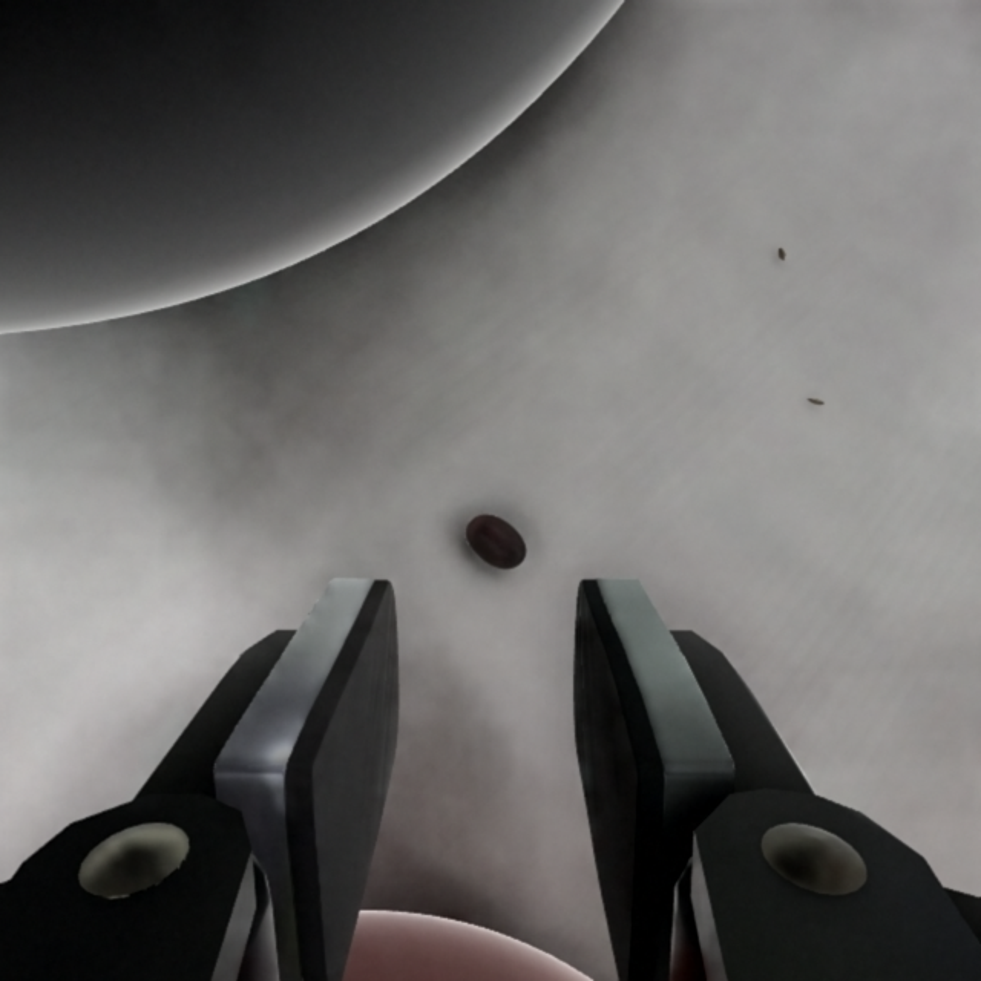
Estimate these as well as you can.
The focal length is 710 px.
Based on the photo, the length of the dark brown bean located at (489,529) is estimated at 1.1 centimeters.
